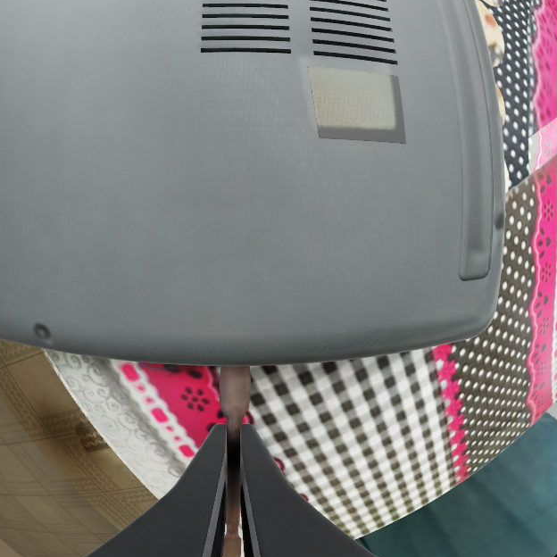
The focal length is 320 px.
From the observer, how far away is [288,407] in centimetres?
10.8

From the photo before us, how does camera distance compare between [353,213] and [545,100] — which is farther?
[545,100]

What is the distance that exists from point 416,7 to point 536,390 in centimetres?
18.9

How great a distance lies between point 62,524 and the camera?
1055 millimetres

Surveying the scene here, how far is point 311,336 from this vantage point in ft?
0.233

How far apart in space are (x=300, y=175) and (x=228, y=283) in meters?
0.026

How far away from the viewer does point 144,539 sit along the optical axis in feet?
0.107

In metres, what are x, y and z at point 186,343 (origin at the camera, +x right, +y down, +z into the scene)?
(-0.020, 0.015, 0.068)

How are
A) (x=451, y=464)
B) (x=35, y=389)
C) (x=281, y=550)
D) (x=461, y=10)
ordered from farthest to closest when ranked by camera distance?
(x=35, y=389), (x=451, y=464), (x=461, y=10), (x=281, y=550)

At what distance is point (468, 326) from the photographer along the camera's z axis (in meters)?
0.078

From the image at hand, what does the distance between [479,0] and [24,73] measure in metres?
0.170

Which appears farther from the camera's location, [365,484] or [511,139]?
[365,484]

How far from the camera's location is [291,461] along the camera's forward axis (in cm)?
11.5

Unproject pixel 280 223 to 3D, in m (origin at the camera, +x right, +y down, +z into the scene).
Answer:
(0.000, -0.011, 0.064)

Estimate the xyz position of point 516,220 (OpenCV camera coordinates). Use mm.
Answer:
(98, -17, 107)

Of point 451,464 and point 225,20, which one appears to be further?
point 451,464

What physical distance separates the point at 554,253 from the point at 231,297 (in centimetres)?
15.0

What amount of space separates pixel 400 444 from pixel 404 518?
122.6cm

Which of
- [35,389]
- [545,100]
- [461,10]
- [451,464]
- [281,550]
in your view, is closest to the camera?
[281,550]

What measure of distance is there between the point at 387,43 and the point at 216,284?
6.7cm

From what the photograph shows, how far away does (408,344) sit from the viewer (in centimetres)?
7.7

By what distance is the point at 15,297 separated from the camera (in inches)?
2.37

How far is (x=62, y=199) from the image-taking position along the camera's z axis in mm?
57
